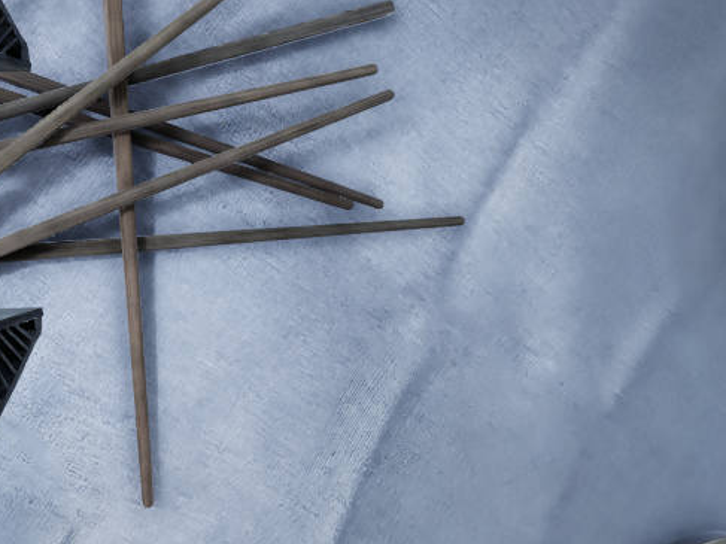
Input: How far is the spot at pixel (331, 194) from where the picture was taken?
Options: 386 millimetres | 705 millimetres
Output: 386 millimetres
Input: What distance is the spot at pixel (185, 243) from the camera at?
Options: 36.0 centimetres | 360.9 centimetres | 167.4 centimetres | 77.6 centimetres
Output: 36.0 centimetres
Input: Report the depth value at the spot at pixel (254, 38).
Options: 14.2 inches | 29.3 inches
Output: 14.2 inches
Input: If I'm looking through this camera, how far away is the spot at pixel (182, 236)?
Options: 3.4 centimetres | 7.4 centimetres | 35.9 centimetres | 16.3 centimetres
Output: 35.9 centimetres
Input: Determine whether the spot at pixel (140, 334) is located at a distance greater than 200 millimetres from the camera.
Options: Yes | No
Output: Yes
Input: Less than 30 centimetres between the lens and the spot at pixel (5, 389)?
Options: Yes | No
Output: Yes
